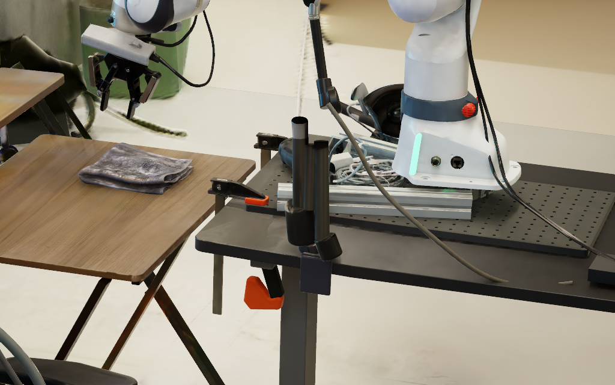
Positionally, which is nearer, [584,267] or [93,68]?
[584,267]

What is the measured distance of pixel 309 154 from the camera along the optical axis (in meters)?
3.82

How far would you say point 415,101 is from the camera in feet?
13.12

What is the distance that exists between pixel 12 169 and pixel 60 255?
455 mm

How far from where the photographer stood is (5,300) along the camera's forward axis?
5.65m

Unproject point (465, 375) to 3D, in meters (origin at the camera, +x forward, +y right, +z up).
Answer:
(5.318, 0.358, -0.414)

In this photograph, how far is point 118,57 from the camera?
14.185ft

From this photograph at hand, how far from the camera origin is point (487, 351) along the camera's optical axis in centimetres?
544.6

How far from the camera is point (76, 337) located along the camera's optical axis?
4039 millimetres

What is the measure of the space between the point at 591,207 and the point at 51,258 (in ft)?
3.10

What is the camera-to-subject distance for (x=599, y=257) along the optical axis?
150.74 inches

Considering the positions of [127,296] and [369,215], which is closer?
[369,215]

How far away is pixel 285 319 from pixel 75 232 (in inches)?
16.15

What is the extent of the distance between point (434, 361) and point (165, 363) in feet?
2.02

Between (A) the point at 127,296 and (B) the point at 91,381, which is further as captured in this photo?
(A) the point at 127,296

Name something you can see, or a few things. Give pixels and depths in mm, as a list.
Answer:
- gray cloth [118,172]: 4350 mm

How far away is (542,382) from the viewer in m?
5.29

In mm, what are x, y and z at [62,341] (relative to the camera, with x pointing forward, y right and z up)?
(5429, -569, -346)
